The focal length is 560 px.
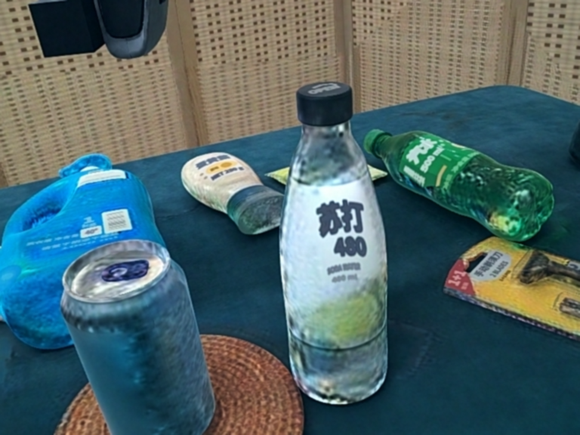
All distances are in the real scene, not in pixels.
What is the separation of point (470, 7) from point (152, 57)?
28.29 inches

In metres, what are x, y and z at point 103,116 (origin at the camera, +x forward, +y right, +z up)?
(1.257, -0.422, 0.228)

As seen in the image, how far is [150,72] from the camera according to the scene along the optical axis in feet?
4.207

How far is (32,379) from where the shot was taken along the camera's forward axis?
0.406 metres

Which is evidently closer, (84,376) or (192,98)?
(84,376)

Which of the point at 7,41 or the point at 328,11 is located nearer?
the point at 7,41

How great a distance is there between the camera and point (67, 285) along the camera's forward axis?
28.3 cm

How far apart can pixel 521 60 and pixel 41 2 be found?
111.5cm

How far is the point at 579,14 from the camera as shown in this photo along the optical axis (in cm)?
106.4

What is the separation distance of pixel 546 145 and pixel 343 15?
95.2 centimetres

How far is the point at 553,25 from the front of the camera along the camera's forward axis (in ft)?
3.620

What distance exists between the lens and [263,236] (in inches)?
21.94

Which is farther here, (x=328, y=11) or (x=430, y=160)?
(x=328, y=11)

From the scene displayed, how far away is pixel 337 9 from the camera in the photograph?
4.911ft

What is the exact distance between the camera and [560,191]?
59.1 centimetres

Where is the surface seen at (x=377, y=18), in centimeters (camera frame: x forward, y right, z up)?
(143.1, 22.6, 51.2)

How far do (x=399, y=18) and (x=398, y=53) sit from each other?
0.280 feet
